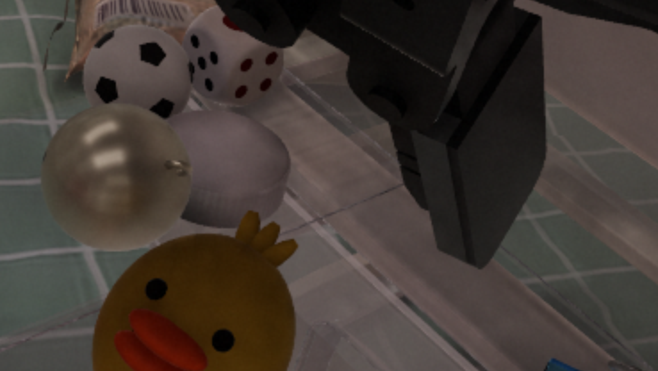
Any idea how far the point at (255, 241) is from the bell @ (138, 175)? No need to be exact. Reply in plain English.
A straight line from the point at (255, 241) to the bell @ (138, 175) would be 3 centimeters long.

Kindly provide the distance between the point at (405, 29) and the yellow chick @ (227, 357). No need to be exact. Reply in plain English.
The 3D distance between the point at (405, 29) and the yellow chick @ (227, 357) comes to 8 centimeters.

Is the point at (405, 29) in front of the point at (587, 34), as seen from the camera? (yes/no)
yes

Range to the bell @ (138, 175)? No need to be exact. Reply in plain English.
The estimated depth of the bell @ (138, 175) from the camera is 21 centimeters.

